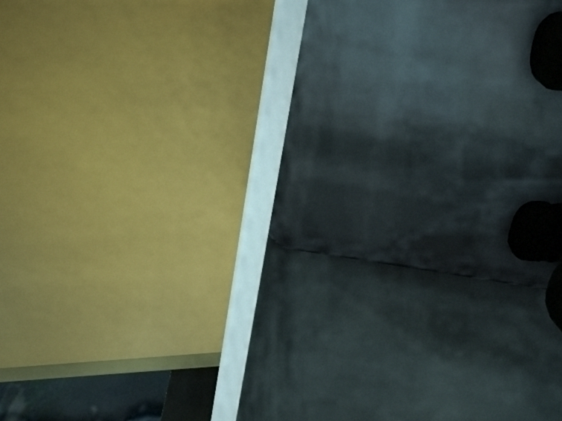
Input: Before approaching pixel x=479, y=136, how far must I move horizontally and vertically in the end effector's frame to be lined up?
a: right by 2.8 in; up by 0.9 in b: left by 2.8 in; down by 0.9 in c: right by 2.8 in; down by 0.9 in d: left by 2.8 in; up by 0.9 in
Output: c
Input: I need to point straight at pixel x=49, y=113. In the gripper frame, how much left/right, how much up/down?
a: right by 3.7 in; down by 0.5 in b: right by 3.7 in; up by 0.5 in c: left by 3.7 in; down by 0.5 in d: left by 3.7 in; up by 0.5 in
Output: c
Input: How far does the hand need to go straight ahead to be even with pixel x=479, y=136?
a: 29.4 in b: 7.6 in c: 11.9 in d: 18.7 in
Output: b
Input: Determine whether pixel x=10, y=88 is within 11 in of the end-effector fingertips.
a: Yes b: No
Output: a
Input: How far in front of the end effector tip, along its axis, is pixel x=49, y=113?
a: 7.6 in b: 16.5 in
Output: a
